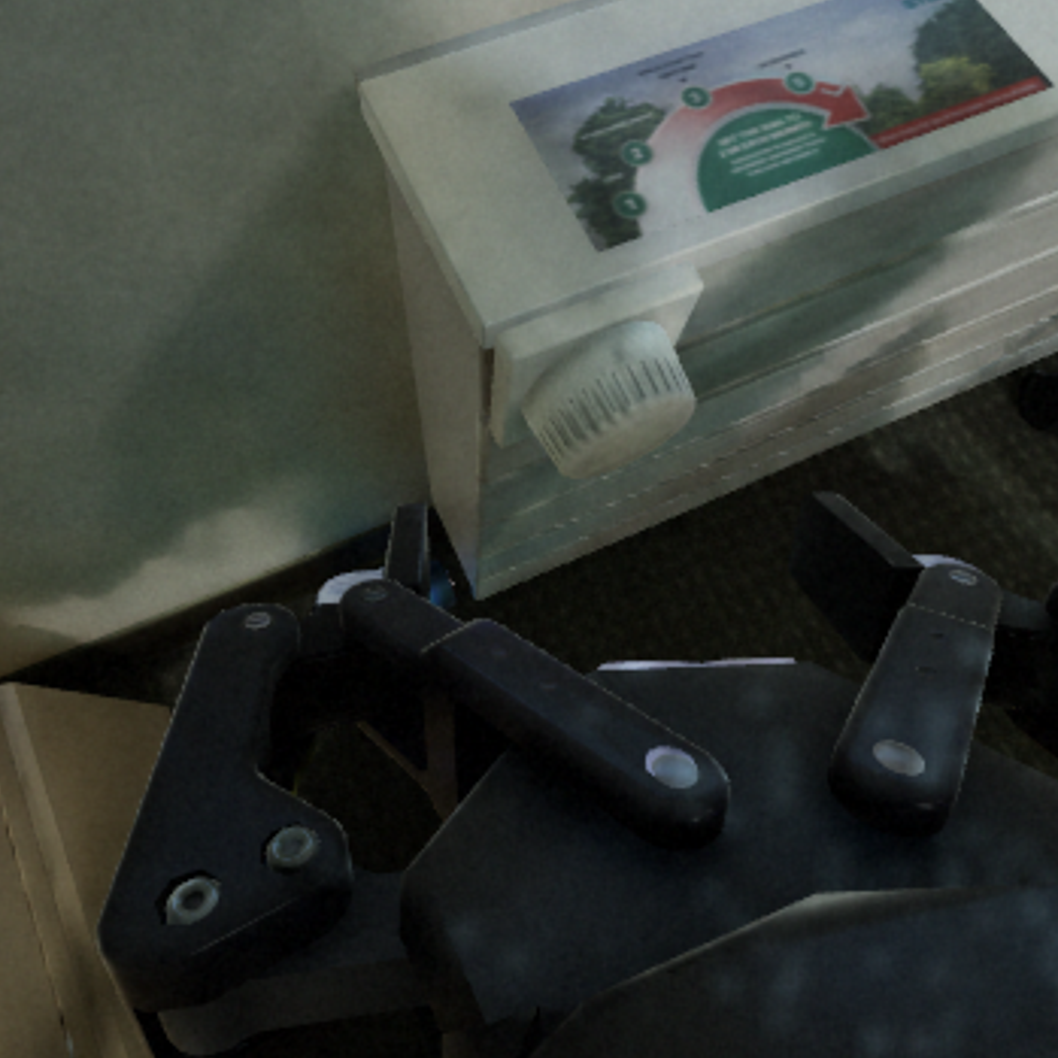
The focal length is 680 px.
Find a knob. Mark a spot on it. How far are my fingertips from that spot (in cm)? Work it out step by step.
Where the fingertips would meet: at (604, 509), depth ≈ 17.0 cm
Knob: at (610, 395), depth ≈ 24.2 cm
Forward = object depth - fingertip depth = 24.2 - 17.0 = 7.2 cm
Right of the fingertips ≈ 1.6 cm
Down from the fingertips ≈ -4.5 cm
Straight-line distance = √(forward² + right² + down²) = √(7.2² + 1.6² + (-4.5)²) = 8.6 cm
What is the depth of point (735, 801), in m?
0.076
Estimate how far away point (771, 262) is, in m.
0.279
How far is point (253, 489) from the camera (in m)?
0.548
